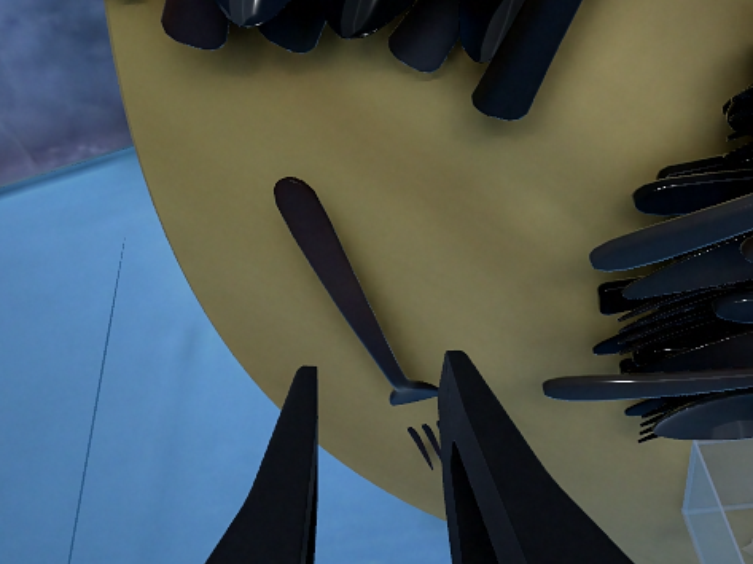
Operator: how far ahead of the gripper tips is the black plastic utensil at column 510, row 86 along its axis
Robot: roughly 60 mm
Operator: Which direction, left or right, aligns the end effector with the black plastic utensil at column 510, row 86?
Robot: right
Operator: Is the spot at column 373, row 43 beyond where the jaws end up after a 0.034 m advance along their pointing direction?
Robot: yes
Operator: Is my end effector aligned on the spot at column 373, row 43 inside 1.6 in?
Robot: yes
